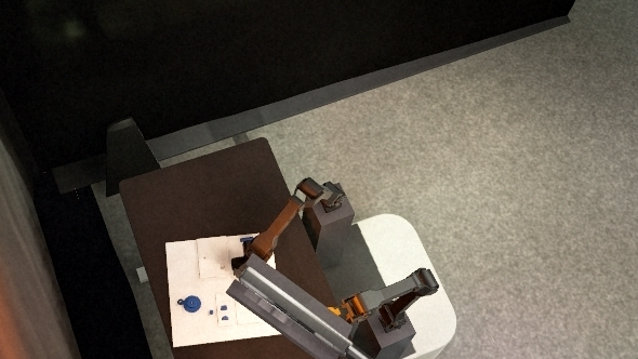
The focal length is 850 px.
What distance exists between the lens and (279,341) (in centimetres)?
297.2

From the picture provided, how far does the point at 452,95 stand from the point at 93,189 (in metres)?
1.897

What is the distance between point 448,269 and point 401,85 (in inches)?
40.67

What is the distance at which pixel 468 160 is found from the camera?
433.3 cm

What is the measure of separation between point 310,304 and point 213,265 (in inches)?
28.29

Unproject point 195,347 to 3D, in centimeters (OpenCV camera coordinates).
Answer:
(-42.5, 57.7, 293.6)

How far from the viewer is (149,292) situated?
12.763ft

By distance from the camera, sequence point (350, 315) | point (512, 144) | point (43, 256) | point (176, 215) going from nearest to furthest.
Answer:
1. point (350, 315)
2. point (176, 215)
3. point (43, 256)
4. point (512, 144)

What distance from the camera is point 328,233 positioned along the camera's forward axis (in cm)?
327.5

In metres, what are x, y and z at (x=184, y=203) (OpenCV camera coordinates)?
(-0.500, 0.090, 3.165)

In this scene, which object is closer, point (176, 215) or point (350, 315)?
point (350, 315)

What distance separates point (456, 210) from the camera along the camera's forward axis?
13.798 feet

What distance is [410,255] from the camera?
375.8cm

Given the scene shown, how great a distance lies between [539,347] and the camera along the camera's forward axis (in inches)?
155.01

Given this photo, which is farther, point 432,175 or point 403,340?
point 432,175

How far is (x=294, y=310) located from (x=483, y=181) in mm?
2147

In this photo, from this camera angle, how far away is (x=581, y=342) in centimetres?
396.6
